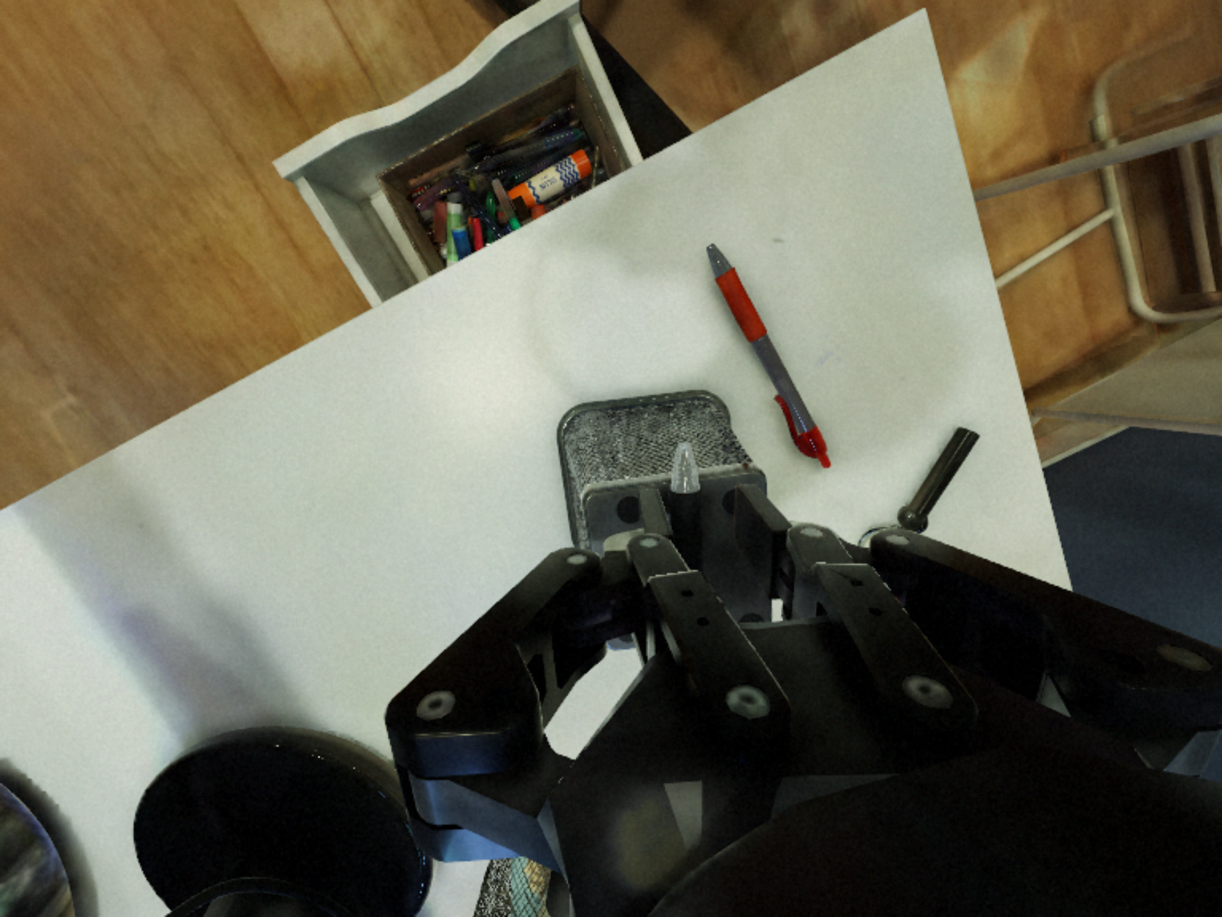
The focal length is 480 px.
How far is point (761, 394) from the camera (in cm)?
27.8
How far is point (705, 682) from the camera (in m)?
0.071
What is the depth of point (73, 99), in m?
0.827
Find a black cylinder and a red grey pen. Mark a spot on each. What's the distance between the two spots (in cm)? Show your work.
Black cylinder: pixel (945, 473), depth ≈ 28.5 cm
Red grey pen: pixel (786, 387), depth ≈ 26.7 cm
Offset across the image ≈ 11.1 cm
Depth offset = 28.5 - 26.7 = 1.8 cm
Distance = √(offset across the image² + depth offset²) = √(11.1² + 1.8²) = 11.2 cm
